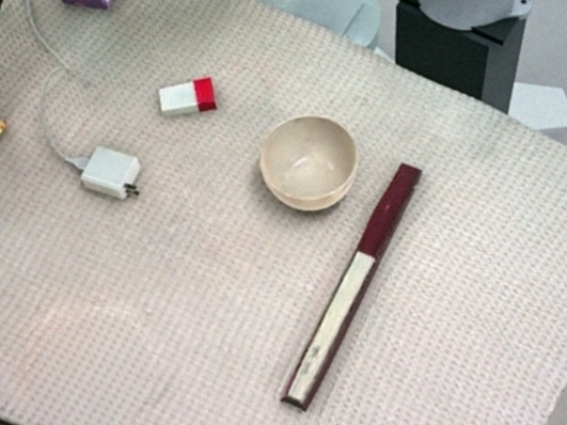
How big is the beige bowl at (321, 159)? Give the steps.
True size ≈ 11.6 cm
Opposite edges: (259, 162), (358, 162)
Apparent size = 358 − 259 = 99 px
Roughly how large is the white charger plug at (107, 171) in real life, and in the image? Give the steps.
True size ≈ 5.7 cm
Opposite edges: (87, 165), (134, 179)
Apparent size = √((134 − 87)² + (179 − 165)²) = 49 px
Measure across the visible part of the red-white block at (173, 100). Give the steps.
True size ≈ 4.4 cm
Opposite edges: (160, 103), (195, 96)
Apparent size = √((195 − 160)² + (103 − 96)²) = 36 px
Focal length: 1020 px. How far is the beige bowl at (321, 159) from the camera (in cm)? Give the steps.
Distance from the camera = focal length × true size ÷ apparent size = 1020 × 11.6 ÷ 99 = 119.5 cm
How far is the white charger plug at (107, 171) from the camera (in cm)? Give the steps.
Distance from the camera = focal length × true size ÷ apparent size = 1020 × 5.7 ÷ 49 = 118.7 cm
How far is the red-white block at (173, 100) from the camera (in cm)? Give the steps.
Distance from the camera = focal length × true size ÷ apparent size = 1020 × 4.4 ÷ 36 = 124.7 cm
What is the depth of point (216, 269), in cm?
119.2
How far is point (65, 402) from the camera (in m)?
1.122
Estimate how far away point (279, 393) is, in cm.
112.7
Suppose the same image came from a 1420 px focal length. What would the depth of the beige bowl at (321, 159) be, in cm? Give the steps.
Distance from the camera = focal length × true size ÷ apparent size = 1420 × 11.6 ÷ 99 = 166.4 cm
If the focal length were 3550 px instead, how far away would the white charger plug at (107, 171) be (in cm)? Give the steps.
Distance from the camera = focal length × true size ÷ apparent size = 3550 × 5.7 ÷ 49 = 413.0 cm
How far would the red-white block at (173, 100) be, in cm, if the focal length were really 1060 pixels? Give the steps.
Distance from the camera = focal length × true size ÷ apparent size = 1060 × 4.4 ÷ 36 = 129.6 cm
